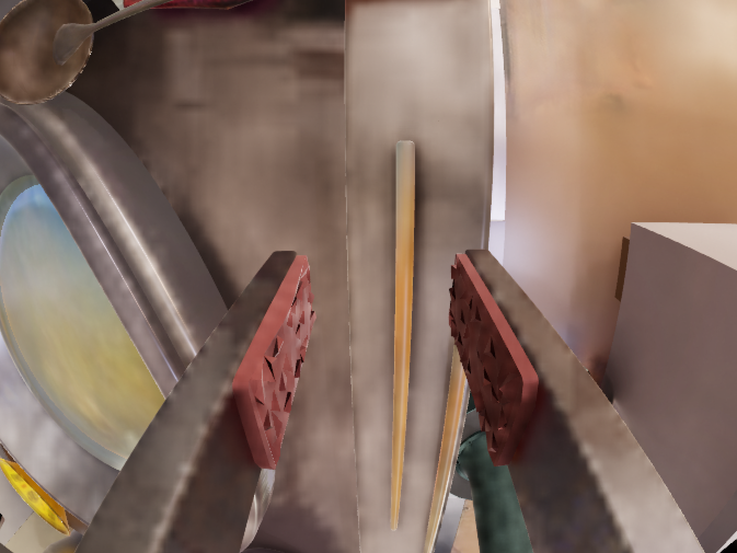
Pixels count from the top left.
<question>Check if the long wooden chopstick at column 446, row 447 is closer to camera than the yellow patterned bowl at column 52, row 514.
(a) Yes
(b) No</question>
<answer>a</answer>
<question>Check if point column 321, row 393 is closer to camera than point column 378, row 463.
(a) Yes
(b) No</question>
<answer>b</answer>
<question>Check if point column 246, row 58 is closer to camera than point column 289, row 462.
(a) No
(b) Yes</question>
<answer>b</answer>
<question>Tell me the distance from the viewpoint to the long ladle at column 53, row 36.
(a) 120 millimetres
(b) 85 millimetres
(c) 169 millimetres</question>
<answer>c</answer>
